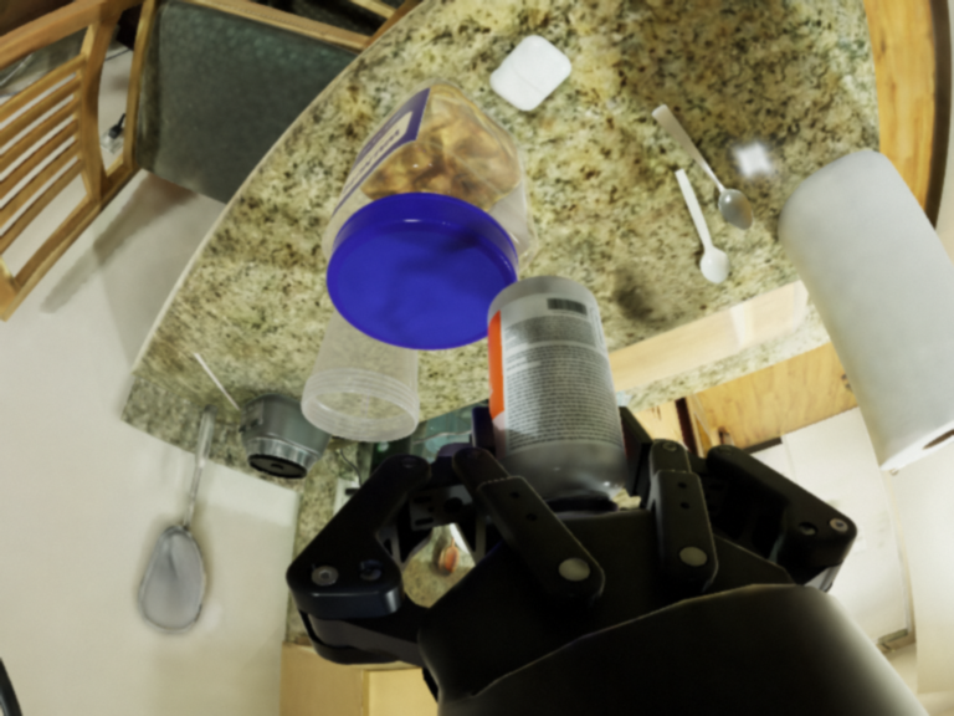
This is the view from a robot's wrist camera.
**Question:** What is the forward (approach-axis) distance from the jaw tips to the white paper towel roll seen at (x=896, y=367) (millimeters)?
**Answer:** 49

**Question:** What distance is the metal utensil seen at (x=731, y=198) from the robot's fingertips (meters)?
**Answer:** 0.351

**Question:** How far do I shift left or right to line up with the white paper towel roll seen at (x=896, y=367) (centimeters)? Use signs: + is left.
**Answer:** -30.3

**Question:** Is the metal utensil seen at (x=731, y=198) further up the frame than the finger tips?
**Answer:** yes

